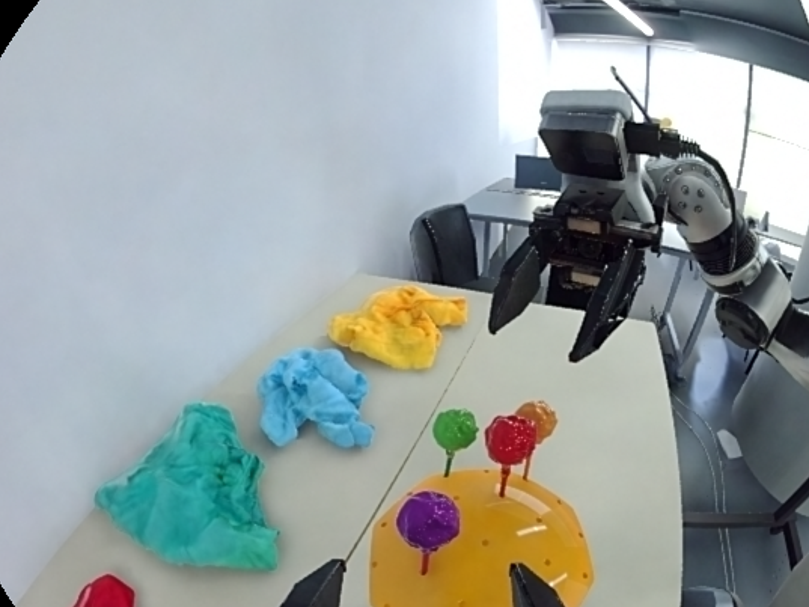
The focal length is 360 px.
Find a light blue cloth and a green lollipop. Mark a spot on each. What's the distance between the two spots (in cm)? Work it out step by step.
Light blue cloth: at (318, 392), depth: about 51.5 cm
Green lollipop: at (448, 430), depth: about 19.6 cm
Gap in the image plane: about 20.1 cm
Depth gap = 51.5 - 19.6 = 31.9 cm
Total distance = sqrt(gap in the image plane^2 + depth gap^2) = sqrt(20.1^2 + 31.9^2) = 37.7 cm
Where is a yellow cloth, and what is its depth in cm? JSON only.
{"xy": [390, 317], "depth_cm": 68.4}
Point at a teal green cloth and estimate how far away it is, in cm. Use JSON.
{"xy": [198, 458], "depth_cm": 38.1}
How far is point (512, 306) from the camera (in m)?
0.178
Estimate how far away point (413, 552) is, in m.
0.179
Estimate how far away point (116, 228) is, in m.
0.360
